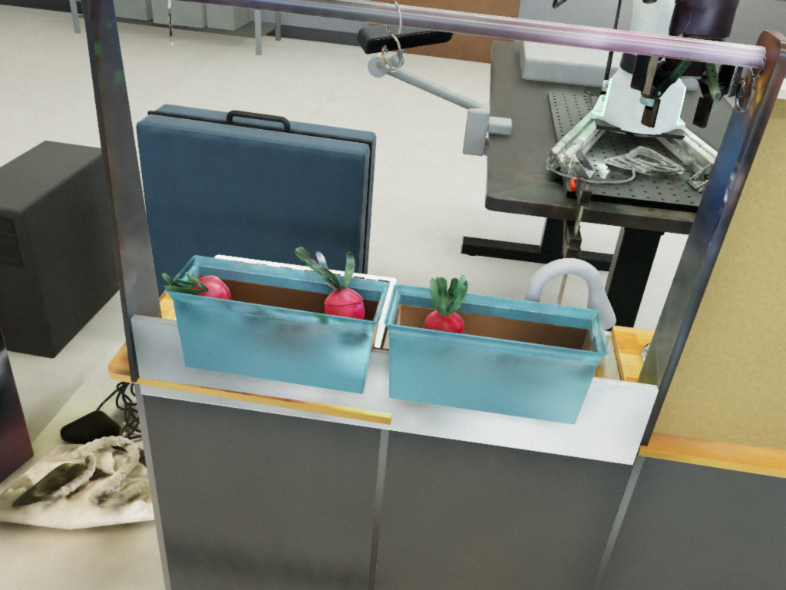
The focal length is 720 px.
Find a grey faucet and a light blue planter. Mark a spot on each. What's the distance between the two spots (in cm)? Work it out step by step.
Grey faucet: pixel (550, 272), depth ≈ 90.1 cm
Light blue planter: pixel (521, 340), depth ≈ 92.5 cm
Offset across the image ≈ 9.2 cm
Depth offset = 92.5 − 90.1 = 2.4 cm
Distance = √(offset across the image² + depth offset²) = √(9.2² + 2.4²) = 9.5 cm
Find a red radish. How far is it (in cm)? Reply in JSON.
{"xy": [351, 300], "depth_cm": 88.3}
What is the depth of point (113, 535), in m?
1.445
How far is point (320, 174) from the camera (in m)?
1.643
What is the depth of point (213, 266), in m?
0.946
